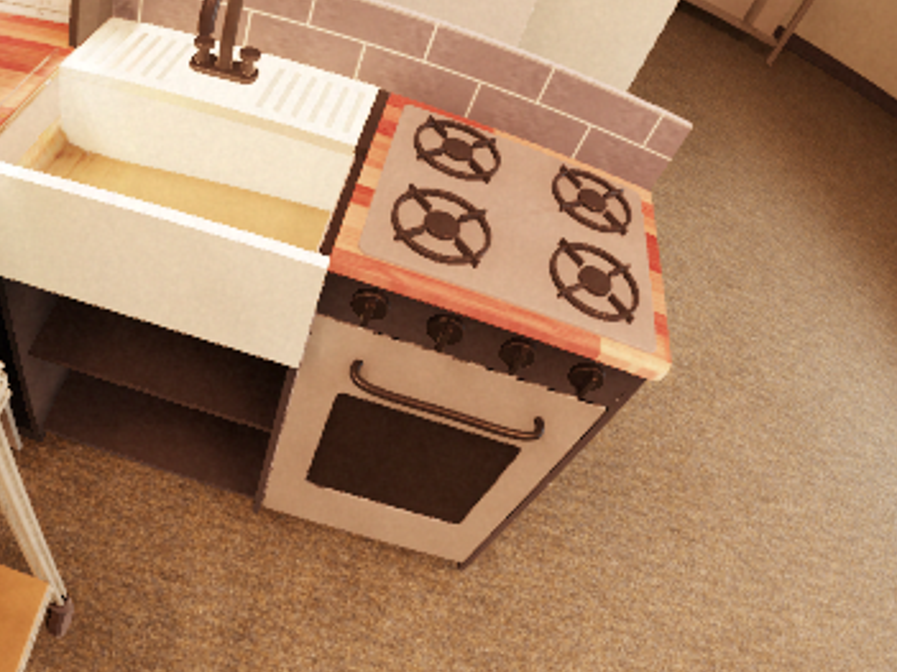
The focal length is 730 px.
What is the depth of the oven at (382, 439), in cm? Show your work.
Physical size ≈ 28.8 cm
Endpoints: (289, 409), (533, 487)
Size in pixels = sqrt((533 - 289)^2 + (487 - 409)^2) = 256 px
Depth = focal length * physical size / size in pixels = 730 * 28.8 / 256 = 82.1 cm
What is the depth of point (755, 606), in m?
1.147
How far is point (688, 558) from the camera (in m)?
1.164
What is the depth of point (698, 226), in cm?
176.2
